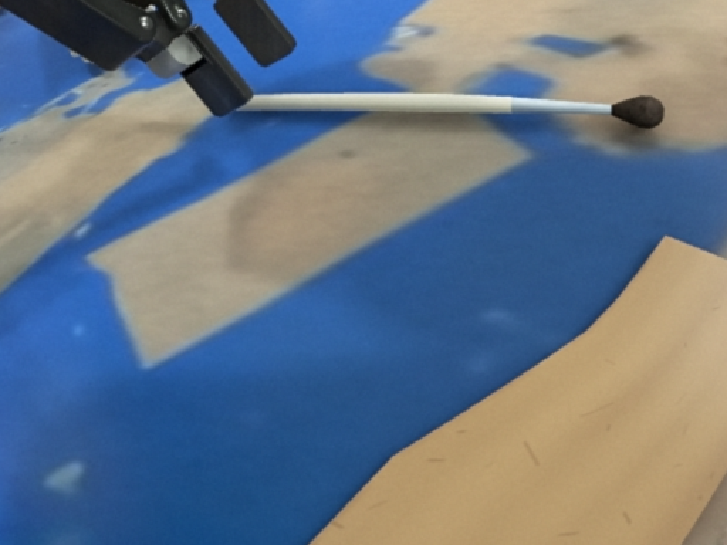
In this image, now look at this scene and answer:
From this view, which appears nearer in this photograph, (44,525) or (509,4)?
(44,525)

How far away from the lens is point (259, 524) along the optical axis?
17.1 cm

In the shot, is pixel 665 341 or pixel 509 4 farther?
pixel 509 4

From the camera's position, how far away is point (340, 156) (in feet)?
0.907

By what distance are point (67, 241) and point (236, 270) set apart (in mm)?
84

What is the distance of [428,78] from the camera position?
307mm

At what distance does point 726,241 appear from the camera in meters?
0.206

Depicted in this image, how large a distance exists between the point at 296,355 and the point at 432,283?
1.84 inches

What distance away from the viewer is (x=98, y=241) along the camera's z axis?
0.881ft

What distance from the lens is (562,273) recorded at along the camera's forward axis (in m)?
0.211

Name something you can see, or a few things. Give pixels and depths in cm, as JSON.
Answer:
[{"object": "loose white brush", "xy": [629, 111], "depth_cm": 24.6}, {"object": "light tan strip", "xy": [670, 379], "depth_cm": 17.3}]

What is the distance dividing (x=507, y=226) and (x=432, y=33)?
5.84 inches

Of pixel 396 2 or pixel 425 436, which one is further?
pixel 396 2

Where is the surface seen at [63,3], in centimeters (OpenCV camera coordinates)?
(-10.2, -9.1, 21.9)

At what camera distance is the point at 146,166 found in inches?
11.84

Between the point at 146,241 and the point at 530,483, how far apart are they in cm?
16.8

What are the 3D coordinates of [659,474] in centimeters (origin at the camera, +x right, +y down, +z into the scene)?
(7.0, 4.8, 15.6)

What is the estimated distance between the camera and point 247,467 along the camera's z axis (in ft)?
0.602
